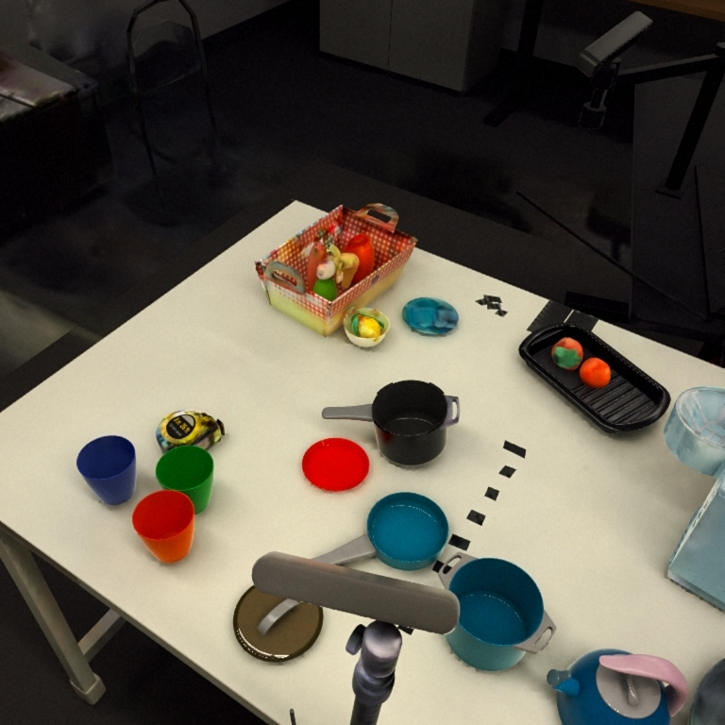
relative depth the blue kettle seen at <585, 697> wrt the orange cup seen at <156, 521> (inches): -6.9
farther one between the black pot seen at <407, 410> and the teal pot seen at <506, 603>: black pot
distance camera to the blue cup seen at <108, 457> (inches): 41.0
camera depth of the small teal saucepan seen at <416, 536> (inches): 39.8
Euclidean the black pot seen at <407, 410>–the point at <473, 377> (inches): 6.2
